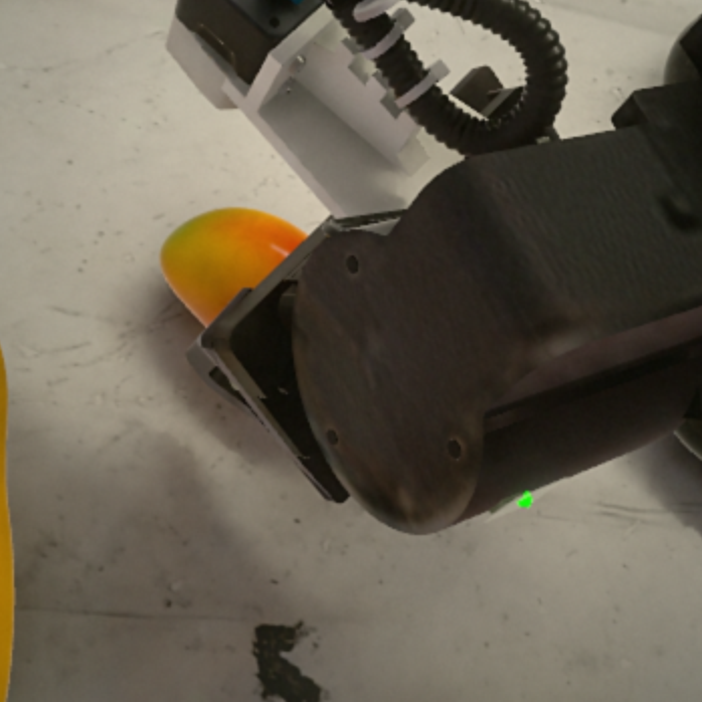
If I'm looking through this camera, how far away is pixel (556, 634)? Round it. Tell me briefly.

It's about 41 cm away.

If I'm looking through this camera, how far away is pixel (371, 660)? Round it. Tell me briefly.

It's about 39 cm away.

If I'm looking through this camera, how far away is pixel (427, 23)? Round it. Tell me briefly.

It's about 51 cm away.

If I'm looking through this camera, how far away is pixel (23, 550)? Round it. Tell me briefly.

It's about 38 cm away.

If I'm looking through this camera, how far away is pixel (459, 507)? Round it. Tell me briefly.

It's about 20 cm away.

